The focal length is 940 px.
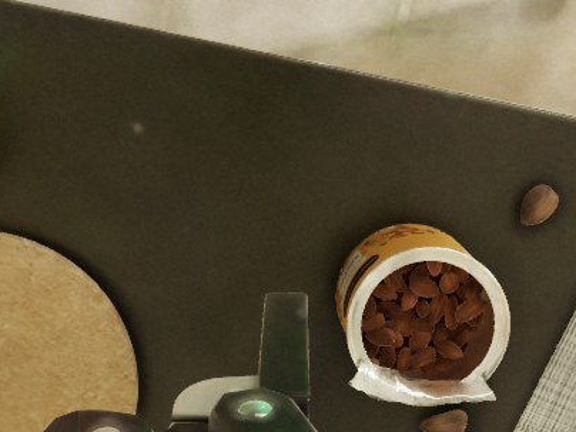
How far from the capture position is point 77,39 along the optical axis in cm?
50.7

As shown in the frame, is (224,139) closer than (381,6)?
Yes

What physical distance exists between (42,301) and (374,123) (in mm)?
210

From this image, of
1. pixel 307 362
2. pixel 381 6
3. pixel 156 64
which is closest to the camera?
pixel 307 362

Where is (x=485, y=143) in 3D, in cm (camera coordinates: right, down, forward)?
(11.2, -4.1, 52.9)

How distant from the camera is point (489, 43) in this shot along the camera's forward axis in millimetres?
1255

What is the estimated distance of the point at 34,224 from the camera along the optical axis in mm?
526

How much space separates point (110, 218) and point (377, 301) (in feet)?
0.516

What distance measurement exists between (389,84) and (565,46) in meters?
0.821

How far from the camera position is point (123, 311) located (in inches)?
21.21

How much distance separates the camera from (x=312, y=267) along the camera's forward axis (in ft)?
1.767

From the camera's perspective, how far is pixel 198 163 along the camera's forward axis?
0.524 metres

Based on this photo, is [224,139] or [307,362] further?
[224,139]

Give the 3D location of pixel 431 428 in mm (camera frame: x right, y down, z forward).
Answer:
(84, 125, 553)

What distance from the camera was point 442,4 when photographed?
1.242 meters

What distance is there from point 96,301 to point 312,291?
12.2cm

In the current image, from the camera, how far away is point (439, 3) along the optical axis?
1.241 m
